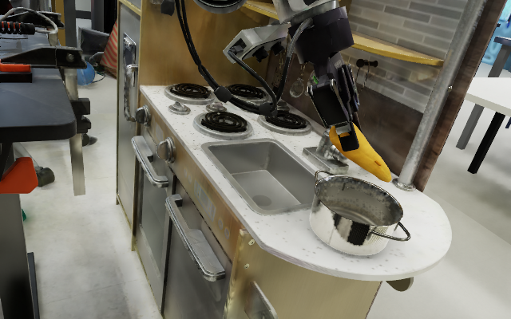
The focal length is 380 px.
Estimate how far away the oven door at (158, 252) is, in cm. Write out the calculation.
Actual size ≈ 46.3 cm
Edge pixels: (153, 139), (161, 313)
Apparent size = sqrt((161 - 153)^2 + (313 - 139)^2) = 174 px
Distance from the camera = focal length * actual size / apparent size = 380 * 46.3 / 174 = 101.1 cm
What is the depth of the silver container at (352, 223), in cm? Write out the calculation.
Actual size ≈ 13.0 cm
Edge pixels: (312, 205), (406, 229)
Apparent size = sqrt((406 - 312)^2 + (229 - 205)^2) = 97 px
Distance from the camera = focal length * actual size / apparent size = 380 * 13.0 / 97 = 50.9 cm
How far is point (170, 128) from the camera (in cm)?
82.1
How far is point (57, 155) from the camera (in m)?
1.699
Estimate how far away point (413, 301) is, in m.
1.282
